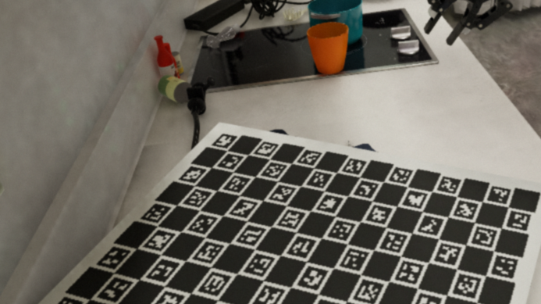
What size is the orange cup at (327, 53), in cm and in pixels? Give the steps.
Actual span: about 10.1 cm
Endpoints: (327, 22), (327, 74)
Apparent span = 74 - 22 = 52 px
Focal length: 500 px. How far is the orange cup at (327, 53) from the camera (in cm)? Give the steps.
Depth = focal length * actual span / apparent span = 500 * 10.1 / 52 = 97.1 cm
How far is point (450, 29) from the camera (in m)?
1.05
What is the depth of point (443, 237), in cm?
51.8
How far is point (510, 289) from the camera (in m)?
0.48
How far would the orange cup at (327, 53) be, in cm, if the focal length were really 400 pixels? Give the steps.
Depth = focal length * actual span / apparent span = 400 * 10.1 / 52 = 77.7 cm
